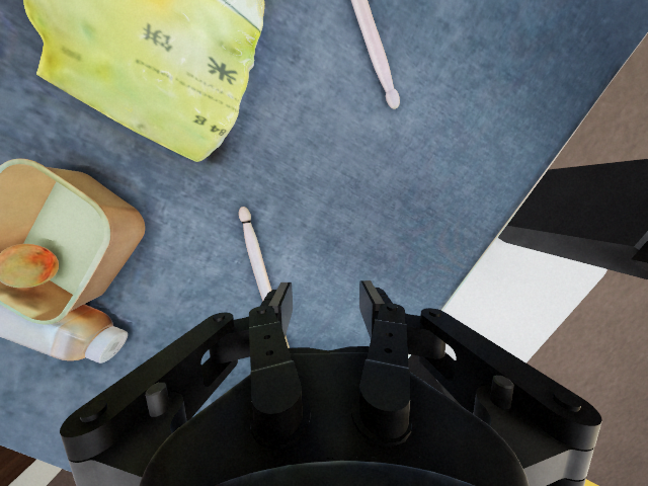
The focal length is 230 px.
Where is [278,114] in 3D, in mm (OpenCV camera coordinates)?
(-52, -149, 262)

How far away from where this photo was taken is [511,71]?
255 millimetres

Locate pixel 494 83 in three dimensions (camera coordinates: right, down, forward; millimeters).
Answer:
(195, -183, 258)

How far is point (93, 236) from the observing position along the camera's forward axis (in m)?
0.285

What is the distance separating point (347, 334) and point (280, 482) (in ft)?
1.049

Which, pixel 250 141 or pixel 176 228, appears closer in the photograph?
pixel 250 141

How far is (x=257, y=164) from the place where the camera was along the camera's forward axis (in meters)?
0.273

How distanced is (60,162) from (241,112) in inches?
8.92

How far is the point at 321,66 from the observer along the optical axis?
0.252 metres

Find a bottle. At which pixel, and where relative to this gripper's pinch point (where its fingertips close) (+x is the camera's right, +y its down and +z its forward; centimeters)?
(32, 335), offset (-34.0, 7.1, 11.1)

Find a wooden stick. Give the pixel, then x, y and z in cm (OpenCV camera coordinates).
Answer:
(260, 277), at (-8.1, 4.5, 28.7)

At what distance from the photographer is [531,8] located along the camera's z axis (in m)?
0.243

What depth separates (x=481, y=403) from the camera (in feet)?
0.221

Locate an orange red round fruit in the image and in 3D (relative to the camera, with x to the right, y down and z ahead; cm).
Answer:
(33,269), at (-33.3, 3.1, 25.9)

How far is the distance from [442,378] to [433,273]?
0.770ft

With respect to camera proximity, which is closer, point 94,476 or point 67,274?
point 94,476

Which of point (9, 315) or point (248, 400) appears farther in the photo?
point (9, 315)

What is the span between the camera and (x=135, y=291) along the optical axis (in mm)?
305

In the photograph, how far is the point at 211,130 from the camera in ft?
0.717

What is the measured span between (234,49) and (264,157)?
10.0cm
